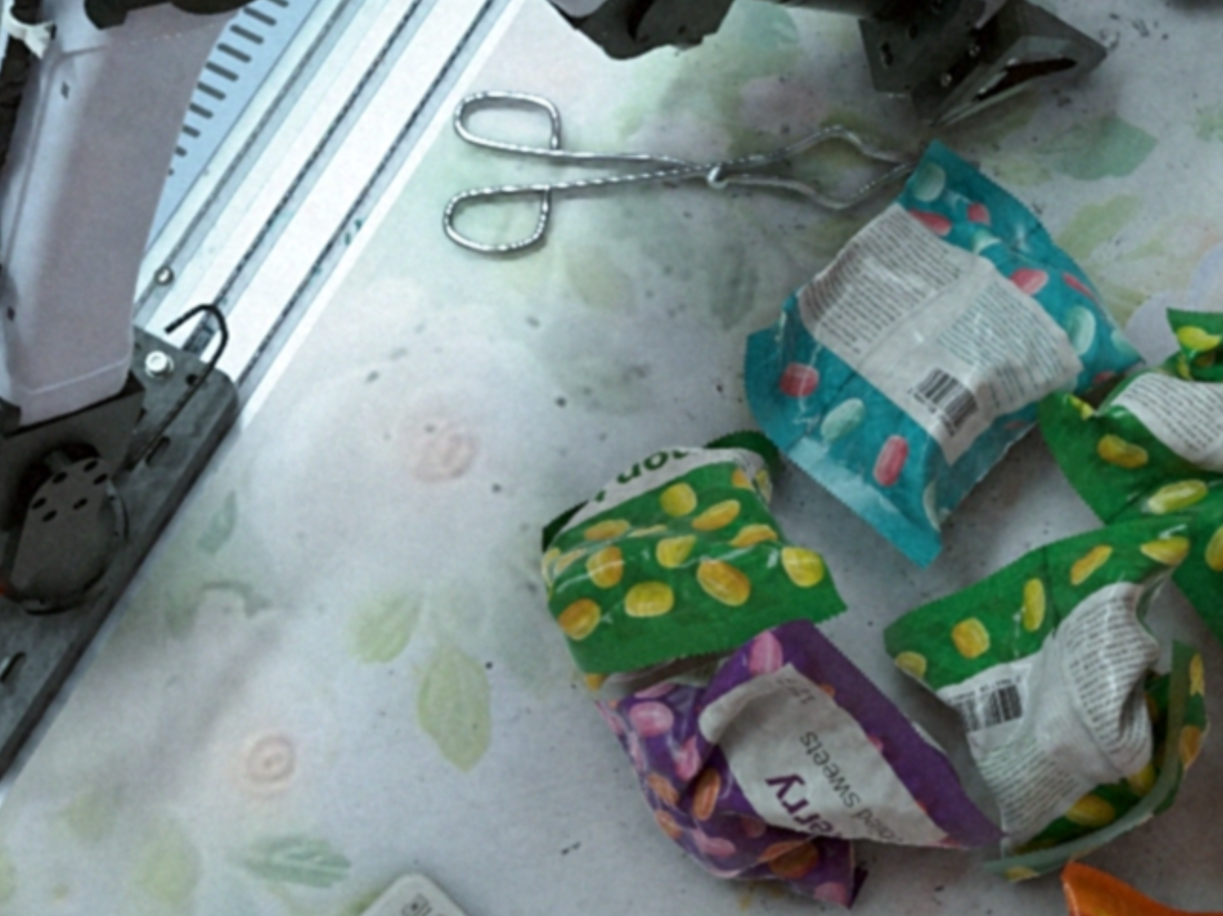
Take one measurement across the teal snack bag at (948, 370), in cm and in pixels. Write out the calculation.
True size ~ 10.7 cm
Edge pixels: (832, 260), (1019, 438)
Apparent size = sqrt((1019 - 832)**2 + (438 - 260)**2) = 258 px
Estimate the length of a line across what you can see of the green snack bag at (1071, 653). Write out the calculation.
True size ~ 11.5 cm
Edge pixels: (1026, 554), (1146, 818)
Apparent size = sqrt((1146 - 1026)**2 + (818 - 554)**2) = 290 px
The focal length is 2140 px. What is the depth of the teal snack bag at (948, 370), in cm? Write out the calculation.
Distance from the camera = focal length * true size / apparent size = 2140 * 10.7 / 258 = 88.8 cm
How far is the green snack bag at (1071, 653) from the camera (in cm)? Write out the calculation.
Distance from the camera = focal length * true size / apparent size = 2140 * 11.5 / 290 = 84.9 cm
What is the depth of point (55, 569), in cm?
86.1
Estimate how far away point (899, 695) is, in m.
0.872
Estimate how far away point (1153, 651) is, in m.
0.786
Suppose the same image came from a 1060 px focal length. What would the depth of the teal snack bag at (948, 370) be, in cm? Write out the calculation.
Distance from the camera = focal length * true size / apparent size = 1060 * 10.7 / 258 = 44.0 cm
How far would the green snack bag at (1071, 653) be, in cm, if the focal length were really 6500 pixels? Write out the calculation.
Distance from the camera = focal length * true size / apparent size = 6500 * 11.5 / 290 = 257.8 cm
